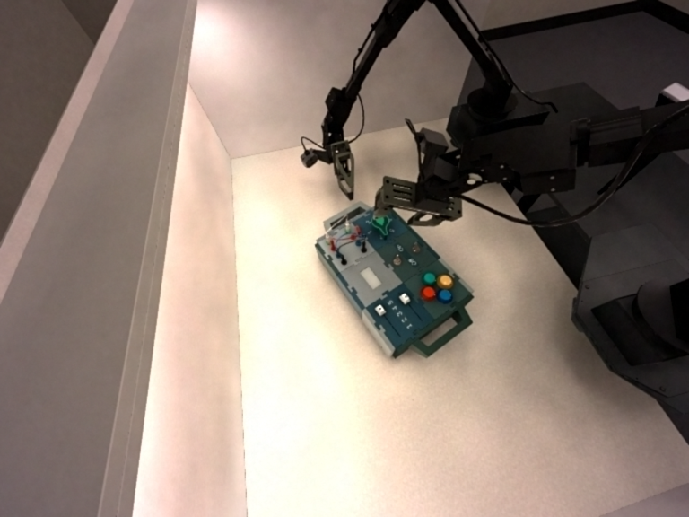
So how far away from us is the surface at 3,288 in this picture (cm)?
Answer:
20.6 cm.
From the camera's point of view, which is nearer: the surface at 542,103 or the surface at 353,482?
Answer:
The surface at 353,482.
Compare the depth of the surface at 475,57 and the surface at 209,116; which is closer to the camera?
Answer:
The surface at 475,57.
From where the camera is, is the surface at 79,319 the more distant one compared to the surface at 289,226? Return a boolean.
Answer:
False
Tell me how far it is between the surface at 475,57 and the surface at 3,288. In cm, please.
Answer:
83.0 cm.
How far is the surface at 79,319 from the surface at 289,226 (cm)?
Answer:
60.7 cm.
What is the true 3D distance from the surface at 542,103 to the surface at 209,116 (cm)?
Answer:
91.0 cm.
